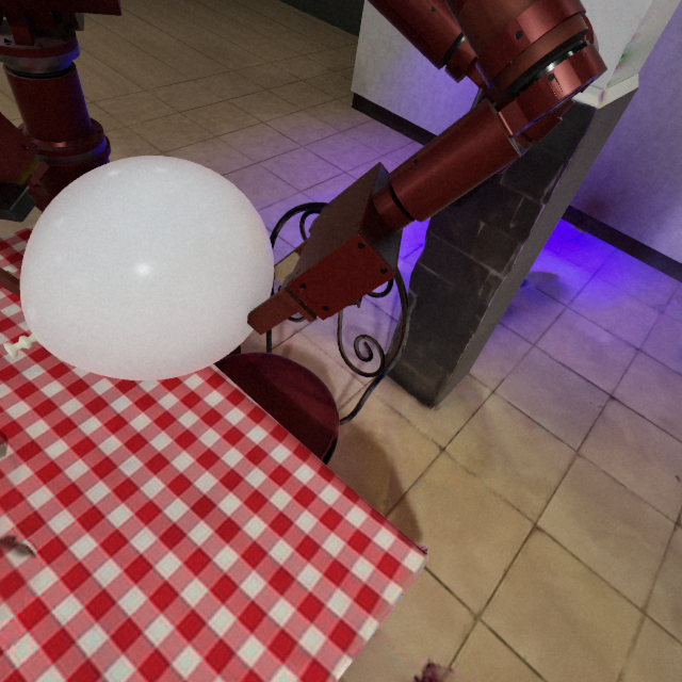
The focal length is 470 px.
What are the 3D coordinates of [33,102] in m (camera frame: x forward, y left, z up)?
(0.721, 0.477, 0.369)

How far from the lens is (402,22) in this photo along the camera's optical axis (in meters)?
0.540

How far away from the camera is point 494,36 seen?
288mm

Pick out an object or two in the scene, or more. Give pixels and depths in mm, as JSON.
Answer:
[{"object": "large white balloon", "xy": [150, 262], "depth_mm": 351}]

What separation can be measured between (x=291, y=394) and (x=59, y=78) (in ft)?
2.013

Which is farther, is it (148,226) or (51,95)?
(51,95)

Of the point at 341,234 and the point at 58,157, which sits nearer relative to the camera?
the point at 341,234

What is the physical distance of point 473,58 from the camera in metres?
0.526

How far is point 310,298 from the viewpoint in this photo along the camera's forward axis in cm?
36.2

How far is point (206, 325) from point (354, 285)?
0.132 m

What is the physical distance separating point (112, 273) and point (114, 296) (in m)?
0.018

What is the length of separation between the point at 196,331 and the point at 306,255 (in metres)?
0.111

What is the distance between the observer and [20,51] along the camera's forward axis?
0.658 meters

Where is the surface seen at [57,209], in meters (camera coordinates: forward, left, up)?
(0.365, 0.223, 0.103)

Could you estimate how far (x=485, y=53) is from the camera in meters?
0.295

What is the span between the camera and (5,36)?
2.208 feet

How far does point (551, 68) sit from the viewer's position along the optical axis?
0.944 ft

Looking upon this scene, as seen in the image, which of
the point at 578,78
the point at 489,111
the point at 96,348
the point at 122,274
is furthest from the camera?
the point at 96,348
